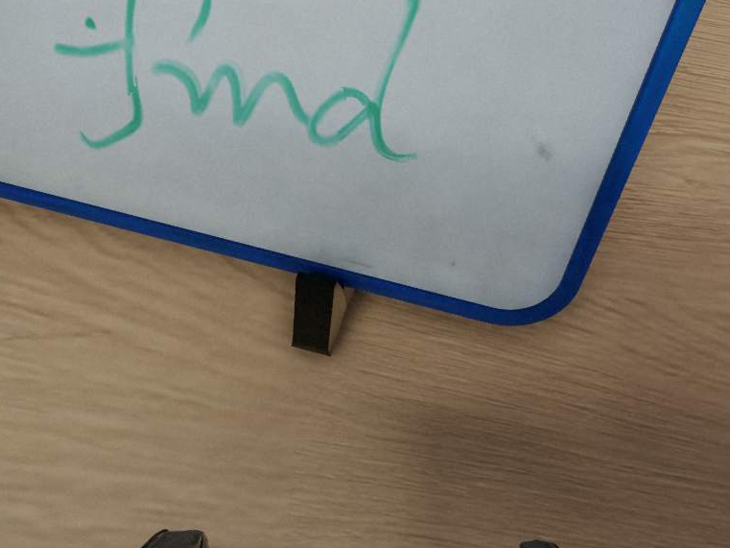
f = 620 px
Depth of the surface at (x=289, y=468) minus depth of the surface at (x=421, y=43)?
0.047 m.

What's the depth of the whiteboard stand seen at (x=323, y=300) in this frame?
0.183 m.

In the actual world, the surface at (x=523, y=145) is how far from the whiteboard stand seen at (x=323, y=300)?
0.072 m.

Taking depth into account, what's the distance between the surface at (x=534, y=392) and the surface at (x=727, y=258)?
0.088 m.

What is the depth value of the surface at (x=434, y=312)?
0.208 m.

If I drew a straight line from the surface at (x=617, y=428) to the surface at (x=289, y=468), how long would it be?
0.103 m.

